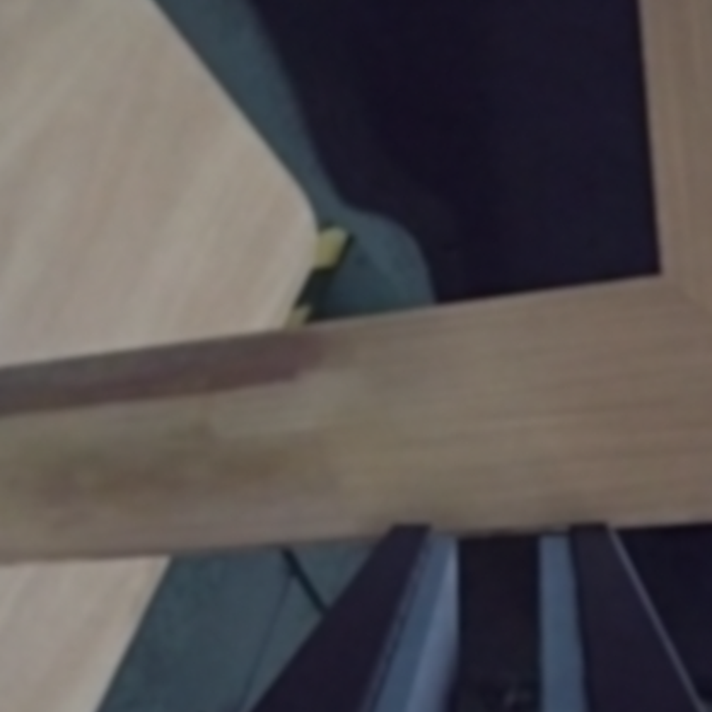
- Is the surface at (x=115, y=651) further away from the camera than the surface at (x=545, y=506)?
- yes
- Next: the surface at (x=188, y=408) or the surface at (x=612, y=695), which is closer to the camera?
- the surface at (x=612, y=695)
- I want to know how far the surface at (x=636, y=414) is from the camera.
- roughly 93 mm
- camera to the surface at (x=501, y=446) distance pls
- roughly 99 mm
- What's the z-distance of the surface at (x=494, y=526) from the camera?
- roughly 97 mm
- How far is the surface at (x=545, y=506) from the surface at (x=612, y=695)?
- roughly 38 mm
